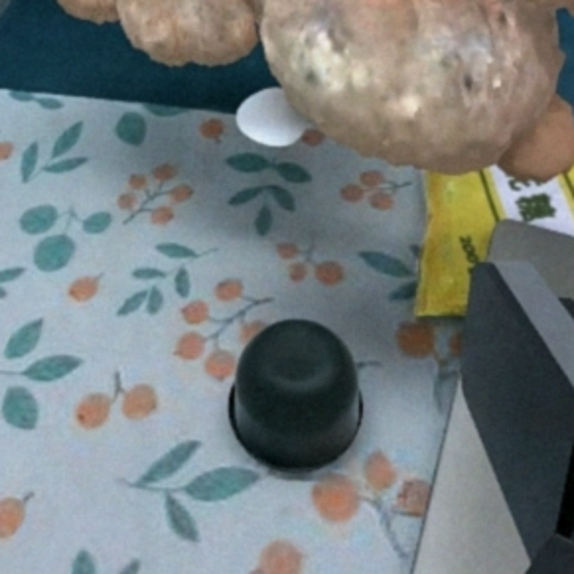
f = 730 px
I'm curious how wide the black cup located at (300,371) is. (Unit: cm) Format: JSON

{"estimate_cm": 7.1}

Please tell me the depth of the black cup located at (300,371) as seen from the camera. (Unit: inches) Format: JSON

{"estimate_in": 16.1}

